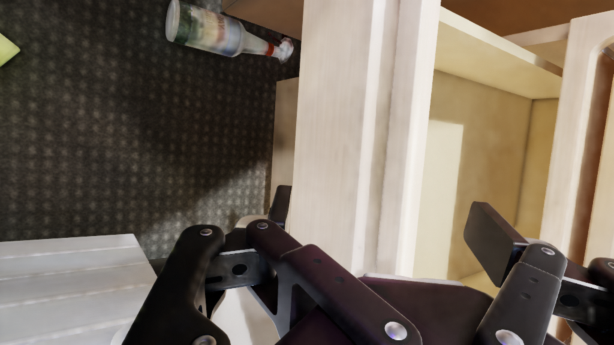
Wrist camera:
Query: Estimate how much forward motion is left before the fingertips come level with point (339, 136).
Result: 107 mm
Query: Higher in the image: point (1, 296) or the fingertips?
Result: the fingertips
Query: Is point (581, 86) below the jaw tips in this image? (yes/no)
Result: no
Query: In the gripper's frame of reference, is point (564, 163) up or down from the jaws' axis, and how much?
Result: 38 mm down
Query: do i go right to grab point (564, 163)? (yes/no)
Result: yes
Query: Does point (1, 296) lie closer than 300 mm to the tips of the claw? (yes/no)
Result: no
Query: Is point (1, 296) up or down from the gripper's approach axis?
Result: down
